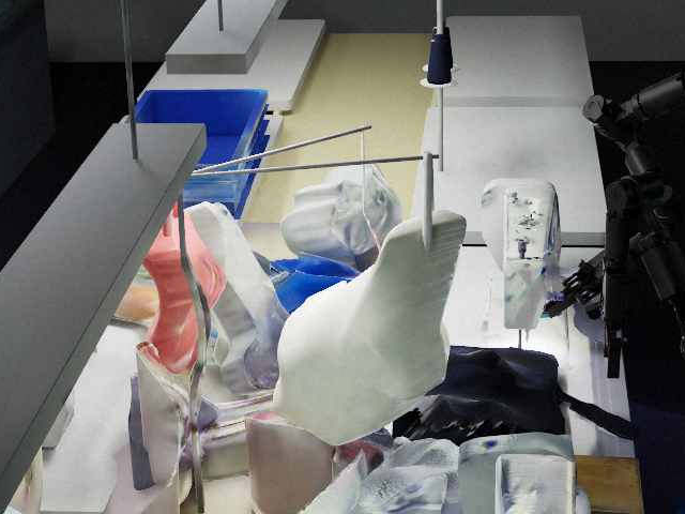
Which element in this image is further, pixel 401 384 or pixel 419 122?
pixel 419 122

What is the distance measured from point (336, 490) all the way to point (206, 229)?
0.80m

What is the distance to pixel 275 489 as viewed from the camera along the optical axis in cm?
323.5

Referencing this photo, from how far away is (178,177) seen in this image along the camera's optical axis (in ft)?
7.46

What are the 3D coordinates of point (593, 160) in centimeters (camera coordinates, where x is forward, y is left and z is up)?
(514.0, -76.7, 29.6)

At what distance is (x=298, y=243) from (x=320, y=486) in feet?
3.89

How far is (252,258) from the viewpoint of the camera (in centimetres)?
366.6

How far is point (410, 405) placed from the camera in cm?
307.3

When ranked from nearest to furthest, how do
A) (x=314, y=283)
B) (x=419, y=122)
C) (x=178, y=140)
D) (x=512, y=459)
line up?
(x=178, y=140) < (x=512, y=459) < (x=314, y=283) < (x=419, y=122)

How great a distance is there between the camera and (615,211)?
3200 millimetres

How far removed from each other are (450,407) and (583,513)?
388mm

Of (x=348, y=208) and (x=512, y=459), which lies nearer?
(x=512, y=459)

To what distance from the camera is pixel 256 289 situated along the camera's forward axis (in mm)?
3631

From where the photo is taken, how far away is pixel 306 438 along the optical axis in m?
3.17

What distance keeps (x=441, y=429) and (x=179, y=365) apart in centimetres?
52.7

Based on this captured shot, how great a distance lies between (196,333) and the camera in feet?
10.64

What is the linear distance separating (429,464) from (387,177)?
7.175 feet

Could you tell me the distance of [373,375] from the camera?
2.97 m

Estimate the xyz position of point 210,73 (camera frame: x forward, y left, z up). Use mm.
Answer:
(2879, 226, 314)

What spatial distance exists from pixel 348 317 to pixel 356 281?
92mm

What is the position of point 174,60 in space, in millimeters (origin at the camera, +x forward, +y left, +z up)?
(2877, 287, 336)

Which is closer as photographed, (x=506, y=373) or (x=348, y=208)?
(x=506, y=373)

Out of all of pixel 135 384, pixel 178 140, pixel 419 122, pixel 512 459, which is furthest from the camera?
pixel 419 122
